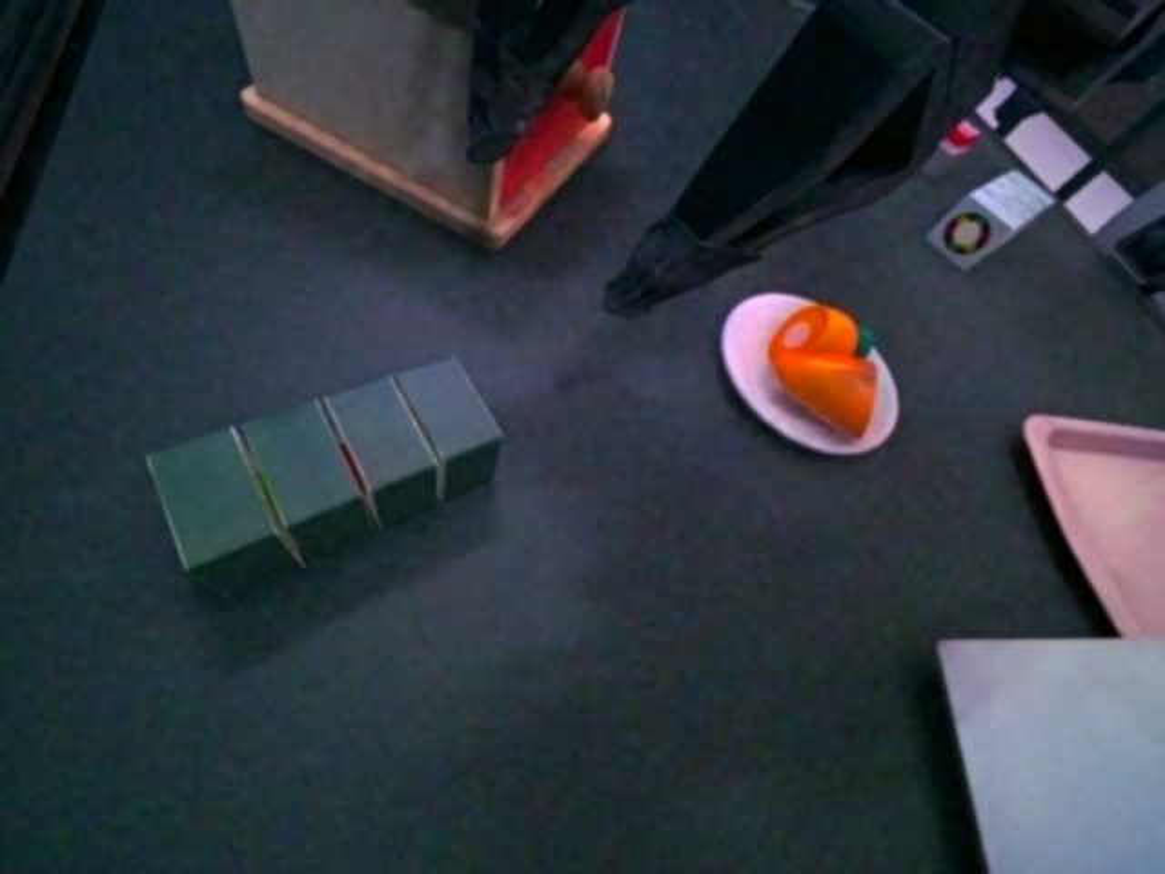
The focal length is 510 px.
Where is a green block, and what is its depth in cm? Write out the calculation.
Location: (303, 430)
Endpoints: (277, 411), (342, 551)
Apparent size = sqrt((342 - 277)^2 + (551 - 411)^2) = 154 px
Actual size ≈ 5.0 cm
Distance from the camera = focal length * actual size / apparent size = 510 * 5.0 / 154 = 16.6 cm
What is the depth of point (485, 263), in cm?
25.5
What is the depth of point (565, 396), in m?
0.228
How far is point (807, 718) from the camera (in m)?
0.185
